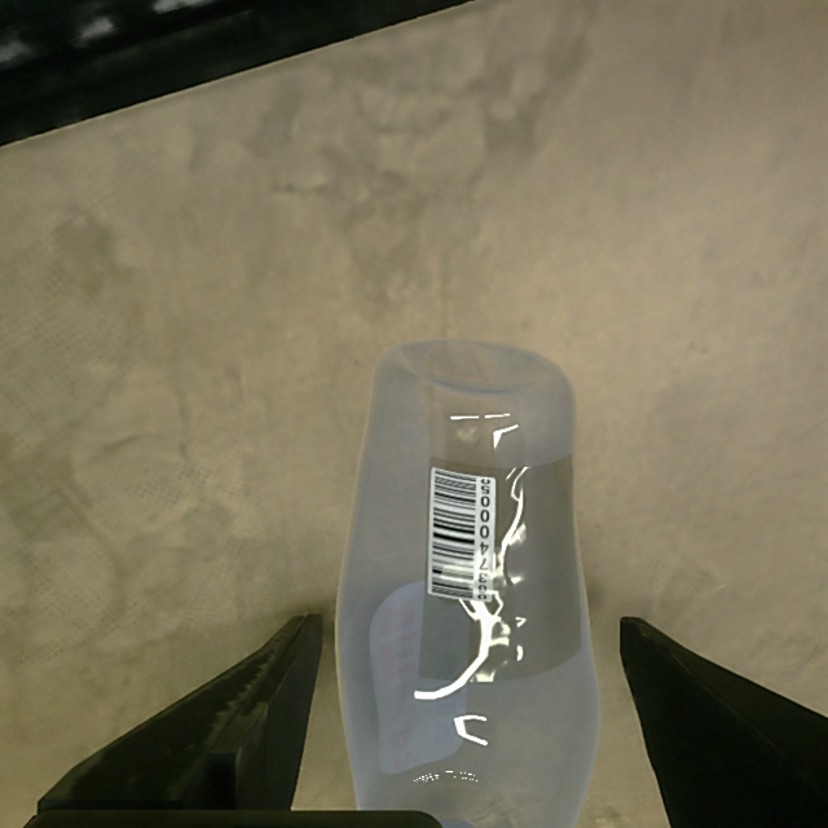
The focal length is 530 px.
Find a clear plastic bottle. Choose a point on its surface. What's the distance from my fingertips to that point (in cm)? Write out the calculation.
Where the fingertips would meet: at (462, 663), depth ≈ 15.5 cm
Clear plastic bottle: at (457, 599), depth ≈ 10.7 cm
Forward = object depth - fingertip depth = 10.7 - 15.5 = -4.8 cm
Right of the fingertips ≈ -0.6 cm
Down from the fingertips ≈ -3.5 cm
Total distance = √(forward² + right² + down²) = √((-4.8)² + (-0.6)² + (-3.5)²) = 6.0 cm
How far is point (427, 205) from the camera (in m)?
0.128
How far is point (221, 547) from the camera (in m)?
0.158
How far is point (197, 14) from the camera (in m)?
0.117
